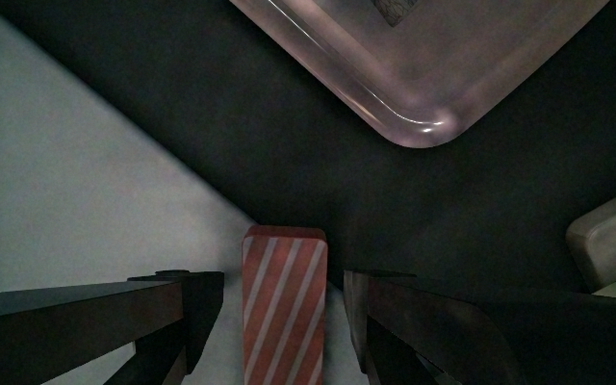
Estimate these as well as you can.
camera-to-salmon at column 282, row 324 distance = 10 cm
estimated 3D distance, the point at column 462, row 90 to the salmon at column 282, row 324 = 9 cm
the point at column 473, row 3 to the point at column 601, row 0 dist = 3 cm
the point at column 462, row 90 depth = 9 cm
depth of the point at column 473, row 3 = 10 cm
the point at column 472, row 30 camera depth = 10 cm
